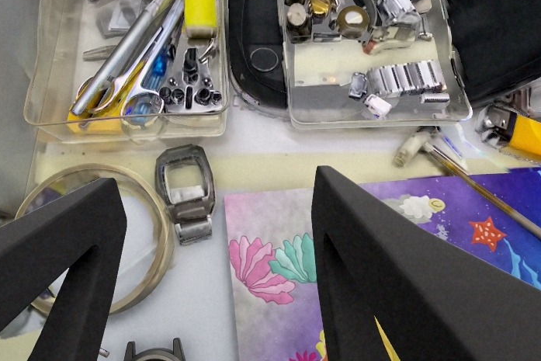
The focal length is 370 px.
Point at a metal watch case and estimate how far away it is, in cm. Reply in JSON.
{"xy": [202, 211], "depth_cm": 21.7}
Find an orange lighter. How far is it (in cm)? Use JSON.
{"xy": [489, 122], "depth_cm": 23.5}
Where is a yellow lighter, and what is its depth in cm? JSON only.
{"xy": [197, 3], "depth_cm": 24.1}
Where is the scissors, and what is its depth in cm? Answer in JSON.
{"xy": [164, 32], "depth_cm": 25.1}
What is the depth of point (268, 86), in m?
0.239
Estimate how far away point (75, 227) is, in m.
0.062
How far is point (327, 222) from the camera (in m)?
0.066
